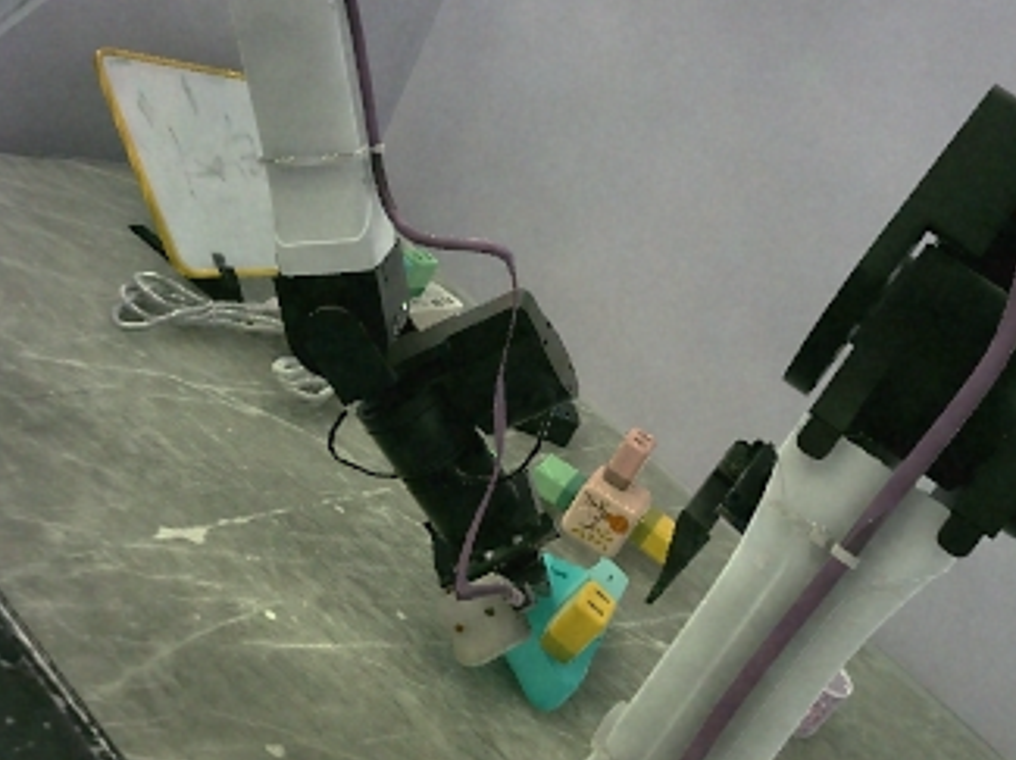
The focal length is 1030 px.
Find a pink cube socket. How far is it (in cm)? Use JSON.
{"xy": [601, 533], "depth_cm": 91.5}
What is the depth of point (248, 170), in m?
1.007
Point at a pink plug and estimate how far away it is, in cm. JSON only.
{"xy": [636, 445], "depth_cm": 90.1}
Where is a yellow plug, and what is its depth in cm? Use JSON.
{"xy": [561, 636], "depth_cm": 70.2}
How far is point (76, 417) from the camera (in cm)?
71.0
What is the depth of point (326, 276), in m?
0.559
